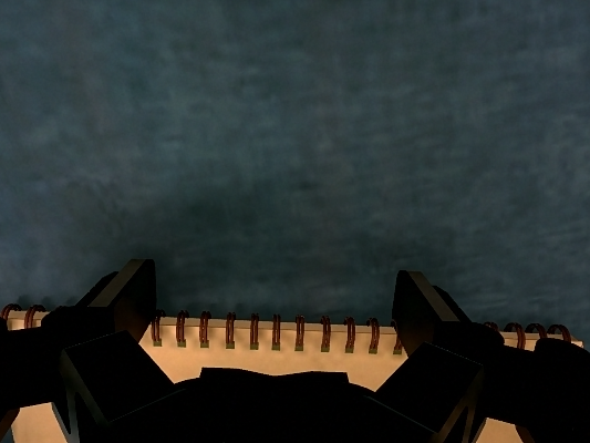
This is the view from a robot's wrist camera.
### So which is further, the spot at pixel (x=116, y=422) or the spot at pixel (x=349, y=330)?
The spot at pixel (x=349, y=330).

### Calculate the distance from the spot at pixel (x=349, y=330) to the spot at pixel (x=116, y=422).
Around 0.095 meters.

### How much distance lies between the spot at pixel (x=135, y=300) and the spot at pixel (x=400, y=401), point to point?
Around 0.086 meters.

### If I'm looking through this camera, how far away is the spot at pixel (x=141, y=297)?
Around 0.131 meters.

### Between the spot at pixel (x=122, y=375) and the spot at pixel (x=135, y=300), which is further from where the shot was taken?
The spot at pixel (x=135, y=300).

### Is the distance from the camera to the spot at pixel (x=400, y=401) smaller than the distance from the camera to the spot at pixel (x=530, y=389)? Answer yes or no.
Yes.

